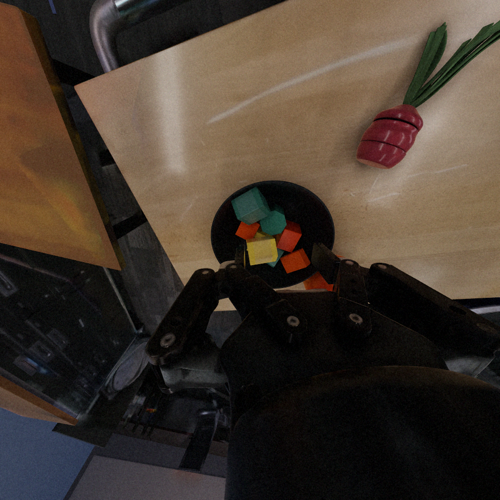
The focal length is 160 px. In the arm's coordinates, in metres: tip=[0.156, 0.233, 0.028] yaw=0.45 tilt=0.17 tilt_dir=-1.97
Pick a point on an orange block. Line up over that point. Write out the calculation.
Orange block: at (289, 263)
Spot straight below the gripper: (274, 221)
Error right in the image ≈ 0.030 m
Error up in the image ≈ -0.068 m
Image right, in the arm's axes = (cos(yaw), sin(yaw)) = (cos(0.45), sin(0.45)) = (0.900, 0.435)
Image up, in the arm's axes = (-sin(yaw), cos(yaw)) = (-0.435, 0.900)
Move = error right × image right + error up × image up = 0.030 × (0.900, 0.435) + (-0.068) × (-0.435, 0.900) = (0.057, -0.048) m
Goal = tip + move = (0.156, 0.233) + (0.057, -0.048) = (0.213, 0.185) m
Length of the move = √(0.057² + (-0.048)²) = 0.075 m
Lined up already (within 0.02 m)? 0.075 ≥ 0.02, so no
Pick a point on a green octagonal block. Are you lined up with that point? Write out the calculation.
Green octagonal block: at (268, 227)
Spot straight below the gripper: (274, 221)
Error right in the image ≈ -0.008 m
Error up in the image ≈ -0.010 m
Image right, in the arm's axes = (cos(yaw), sin(yaw)) = (cos(0.45), sin(0.45)) = (0.900, 0.435)
Image up, in the arm's axes = (-sin(yaw), cos(yaw)) = (-0.435, 0.900)
Move = error right × image right + error up × image up = -0.008 × (0.900, 0.435) + (-0.010) × (-0.435, 0.900) = (-0.003, -0.012) m
Goal = tip + move = (0.156, 0.233) + (-0.003, -0.012) = (0.153, 0.221) m
Length of the move = √((-0.003)² + (-0.012)²) = 0.012 m
Lined up (within 0.02 m)? 0.012 < 0.02, so yes
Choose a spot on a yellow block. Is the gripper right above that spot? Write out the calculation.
Yellow block: at (257, 256)
Spot straight below the gripper: (274, 221)
Error right in the image ≈ -0.021 m
Error up in the image ≈ -0.037 m
Image right, in the arm's axes = (cos(yaw), sin(yaw)) = (cos(0.45), sin(0.45)) = (0.900, 0.435)
Image up, in the arm's axes = (-sin(yaw), cos(yaw)) = (-0.435, 0.900)
Move = error right × image right + error up × image up = -0.021 × (0.900, 0.435) + (-0.037) × (-0.435, 0.900) = (-0.003, -0.042) m
Goal = tip + move = (0.156, 0.233) + (-0.003, -0.042) = (0.153, 0.191) m
Length of the move = √((-0.003)² + (-0.042)²) = 0.042 m
Lined up (within 0.02 m)? 0.042 ≥ 0.02, so no
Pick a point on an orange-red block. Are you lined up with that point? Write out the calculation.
Orange-red block: at (293, 235)
Spot straight below the gripper: (274, 221)
Error right in the image ≈ 0.030 m
Error up in the image ≈ -0.021 m
Image right, in the arm's axes = (cos(yaw), sin(yaw)) = (cos(0.45), sin(0.45)) = (0.900, 0.435)
Image up, in the arm's axes = (-sin(yaw), cos(yaw)) = (-0.435, 0.900)
Move = error right × image right + error up × image up = 0.030 × (0.900, 0.435) + (-0.021) × (-0.435, 0.900) = (0.036, -0.006) m
Goal = tip + move = (0.156, 0.233) + (0.036, -0.006) = (0.192, 0.227) m
Length of the move = √(0.036² + (-0.006)²) = 0.036 m
Lined up (within 0.02 m)? 0.036 ≥ 0.02, so no
